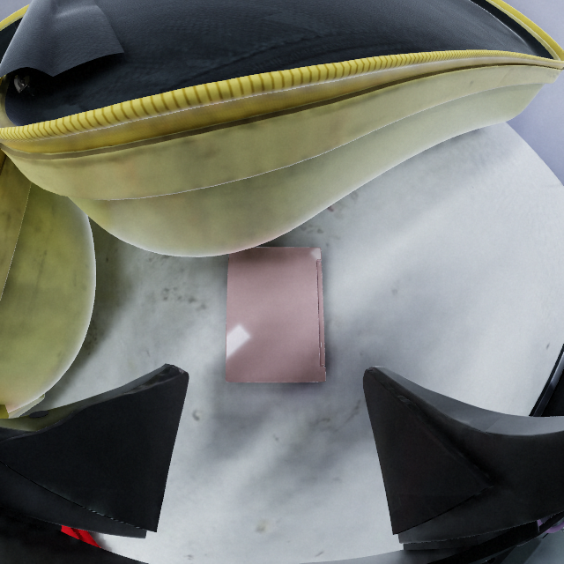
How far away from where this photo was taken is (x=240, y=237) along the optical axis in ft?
0.32

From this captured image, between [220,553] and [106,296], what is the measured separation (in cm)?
18.1

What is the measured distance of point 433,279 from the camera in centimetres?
17.0

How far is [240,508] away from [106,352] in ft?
0.41

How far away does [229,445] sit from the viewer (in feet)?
0.47

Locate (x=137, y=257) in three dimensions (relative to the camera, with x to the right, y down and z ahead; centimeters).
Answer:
(-9.2, -1.6, 17.0)

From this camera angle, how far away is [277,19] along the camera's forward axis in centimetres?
8.7

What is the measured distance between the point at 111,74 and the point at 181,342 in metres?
0.14

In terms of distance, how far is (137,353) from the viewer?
15.4 cm

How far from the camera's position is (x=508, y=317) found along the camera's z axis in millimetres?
165

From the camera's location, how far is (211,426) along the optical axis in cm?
14.5

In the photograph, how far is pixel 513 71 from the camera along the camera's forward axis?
7.9 centimetres

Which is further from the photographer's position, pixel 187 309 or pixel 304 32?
pixel 187 309

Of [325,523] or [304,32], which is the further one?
[325,523]

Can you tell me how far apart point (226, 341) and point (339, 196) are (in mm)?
90

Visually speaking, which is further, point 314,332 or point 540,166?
point 540,166

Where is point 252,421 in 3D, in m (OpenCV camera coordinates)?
(-0.016, 0.077, 0.147)

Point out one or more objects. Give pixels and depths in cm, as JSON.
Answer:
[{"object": "flat pink box", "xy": [290, 310], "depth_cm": 15.1}]
